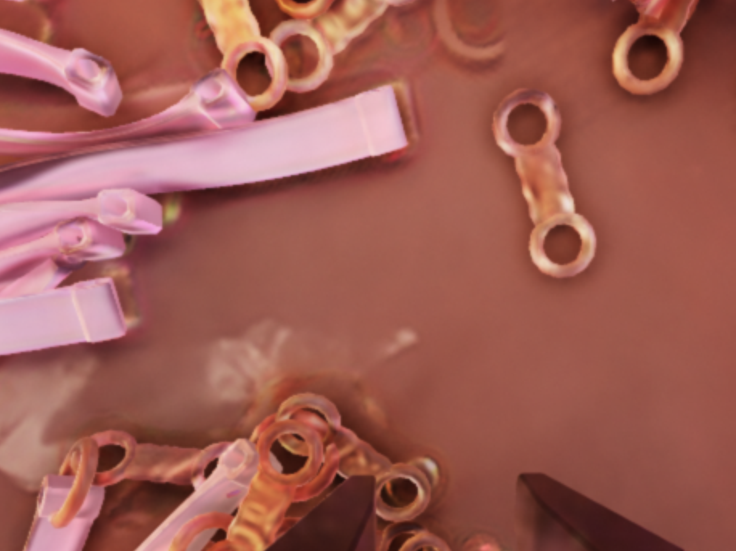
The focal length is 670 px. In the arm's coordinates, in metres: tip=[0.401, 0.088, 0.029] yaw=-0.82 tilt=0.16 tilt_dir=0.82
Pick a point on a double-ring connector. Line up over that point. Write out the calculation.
Double-ring connector: pixel (534, 177)
Spot straight below the gripper: (418, 384)
Gap right in the image ≈ 0.036 m
Gap up in the image ≈ 0.065 m
Image right, in the arm's axes = (cos(yaw), sin(yaw)) = (cos(-0.82), sin(-0.82)) = (0.682, -0.731)
Image up, in the arm's axes = (-sin(yaw), cos(yaw)) = (0.731, 0.682)
Move = gap right · image right + gap up · image up = 0.036 · (0.682, -0.731) + 0.065 · (0.731, 0.682) = (0.072, 0.018) m
Target = tip + move = (0.401, 0.088) + (0.072, 0.018) = (0.473, 0.106) m
Length of the move = √(0.072² + 0.018²) = 0.074 m
Already lined up (within 0.02 m)? 0.074 ≥ 0.02, so no
